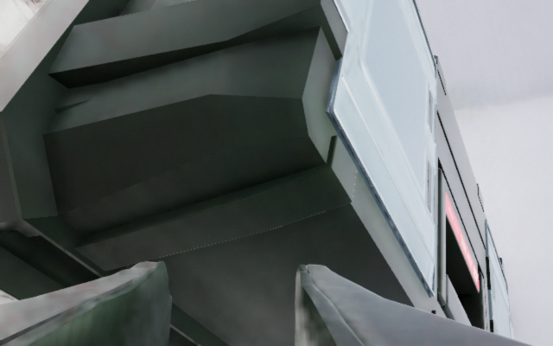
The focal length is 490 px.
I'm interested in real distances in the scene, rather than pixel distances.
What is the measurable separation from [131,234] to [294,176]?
0.174ft

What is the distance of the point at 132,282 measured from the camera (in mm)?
69

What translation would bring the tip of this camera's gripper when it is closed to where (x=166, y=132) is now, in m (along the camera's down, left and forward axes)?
(-0.024, 0.020, 0.034)

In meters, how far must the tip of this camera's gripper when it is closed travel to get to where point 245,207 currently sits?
0.038

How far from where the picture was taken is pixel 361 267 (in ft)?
0.503

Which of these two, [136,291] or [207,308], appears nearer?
[136,291]

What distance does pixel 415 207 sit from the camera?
184mm

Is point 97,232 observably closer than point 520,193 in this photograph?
Yes

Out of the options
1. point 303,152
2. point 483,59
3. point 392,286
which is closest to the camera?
point 303,152

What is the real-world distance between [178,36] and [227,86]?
29 millimetres

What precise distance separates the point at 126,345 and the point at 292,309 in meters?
0.121

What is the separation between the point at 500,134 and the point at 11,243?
57.3 centimetres

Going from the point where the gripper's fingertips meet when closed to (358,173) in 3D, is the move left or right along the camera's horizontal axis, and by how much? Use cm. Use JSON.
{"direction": "right", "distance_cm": 3.2}

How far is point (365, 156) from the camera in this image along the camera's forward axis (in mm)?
143

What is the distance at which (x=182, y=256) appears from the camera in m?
0.154

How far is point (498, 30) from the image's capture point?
21.37 inches

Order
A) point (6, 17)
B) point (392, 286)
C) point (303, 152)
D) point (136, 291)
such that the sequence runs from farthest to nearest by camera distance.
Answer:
point (6, 17), point (392, 286), point (303, 152), point (136, 291)

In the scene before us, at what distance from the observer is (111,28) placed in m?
0.152

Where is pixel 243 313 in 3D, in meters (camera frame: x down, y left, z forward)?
(0.052, 0.012, 0.181)

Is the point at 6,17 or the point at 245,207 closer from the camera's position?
the point at 245,207

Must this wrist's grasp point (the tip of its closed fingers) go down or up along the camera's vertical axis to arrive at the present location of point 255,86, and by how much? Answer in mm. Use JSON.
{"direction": "up", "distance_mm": 35}

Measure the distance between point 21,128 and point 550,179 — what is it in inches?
21.12

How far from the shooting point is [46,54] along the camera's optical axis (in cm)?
15.2

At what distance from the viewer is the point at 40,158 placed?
14.1 centimetres

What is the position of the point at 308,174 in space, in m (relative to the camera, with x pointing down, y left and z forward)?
(0.000, -0.008, 0.120)

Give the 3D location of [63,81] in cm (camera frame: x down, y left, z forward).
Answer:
(-2.8, 6.6, 15.0)

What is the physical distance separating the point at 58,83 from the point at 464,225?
0.236 metres
